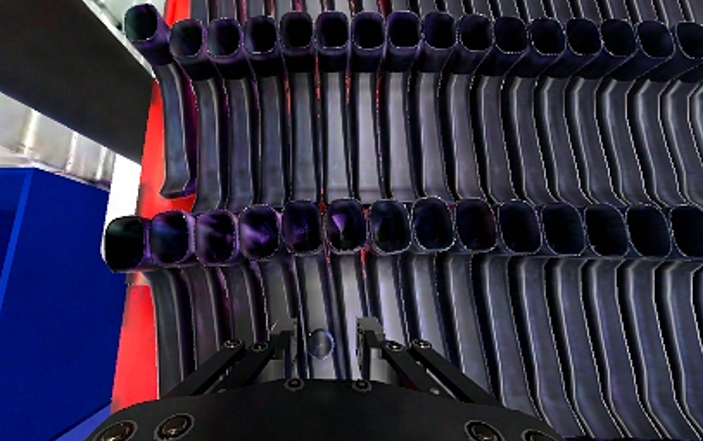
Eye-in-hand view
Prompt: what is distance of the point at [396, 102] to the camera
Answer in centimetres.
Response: 20.7 cm

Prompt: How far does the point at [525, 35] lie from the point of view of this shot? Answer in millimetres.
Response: 192 mm

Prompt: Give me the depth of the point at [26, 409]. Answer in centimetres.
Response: 50.0 cm

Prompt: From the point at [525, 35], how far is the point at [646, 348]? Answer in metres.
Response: 0.227 m

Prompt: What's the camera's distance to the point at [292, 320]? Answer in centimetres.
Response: 11.3 cm

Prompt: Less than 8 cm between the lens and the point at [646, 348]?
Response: No

